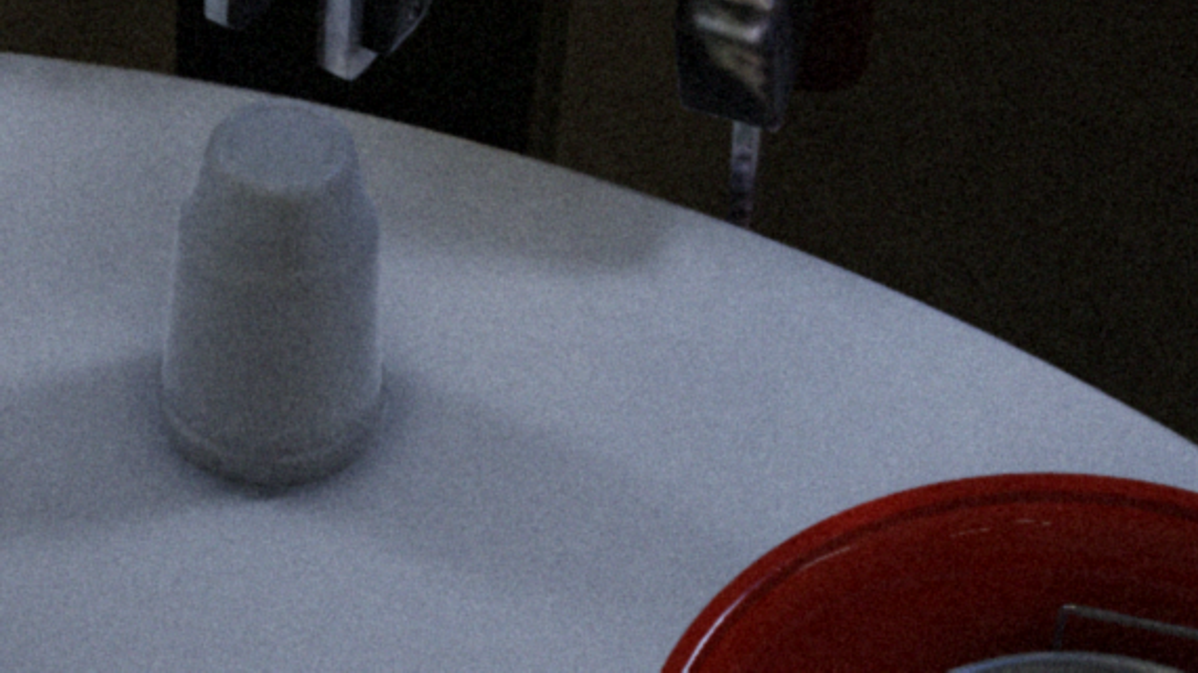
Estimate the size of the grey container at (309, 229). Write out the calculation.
True size ≈ 7.8 cm
Opposite edges: (270, 98), (270, 487)
Apparent size = 487 - 98 = 389 px
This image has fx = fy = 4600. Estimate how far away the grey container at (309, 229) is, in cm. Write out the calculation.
Depth = focal length · true size / apparent size = 4600 · 7.8 / 389 = 92.2 cm
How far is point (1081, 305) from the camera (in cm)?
200.6
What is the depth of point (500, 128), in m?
1.107
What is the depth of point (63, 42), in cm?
207.3
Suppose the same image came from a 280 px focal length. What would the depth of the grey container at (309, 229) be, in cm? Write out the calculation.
Depth = focal length · true size / apparent size = 280 · 7.8 / 389 = 5.6 cm
